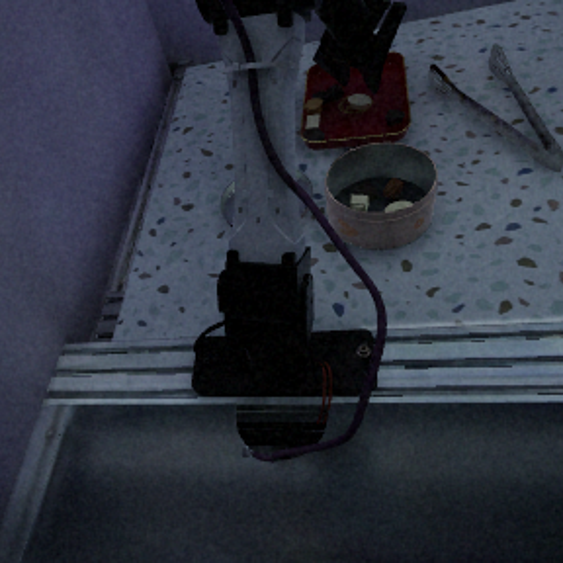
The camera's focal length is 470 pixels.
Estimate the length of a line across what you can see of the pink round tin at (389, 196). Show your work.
Physical span ≈ 12.6 cm
Endpoints: (326, 196), (435, 196)
Span in pixels = 435 − 326 = 109 px
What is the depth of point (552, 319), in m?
0.490
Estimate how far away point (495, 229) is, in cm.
57.6
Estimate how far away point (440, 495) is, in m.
0.414
